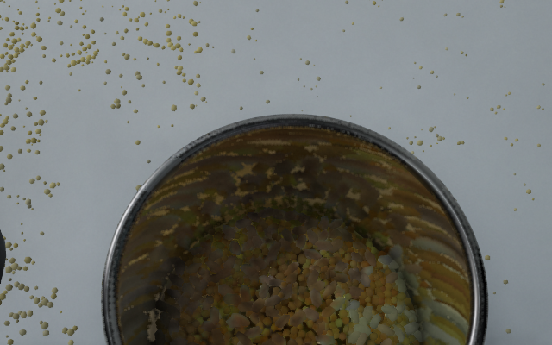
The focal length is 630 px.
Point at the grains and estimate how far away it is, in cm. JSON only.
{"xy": [324, 243], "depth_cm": 15.3}
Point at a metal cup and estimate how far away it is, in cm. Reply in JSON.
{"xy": [400, 207], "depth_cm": 13.4}
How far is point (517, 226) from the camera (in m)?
0.20
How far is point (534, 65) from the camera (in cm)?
22.2
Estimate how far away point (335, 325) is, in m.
0.14
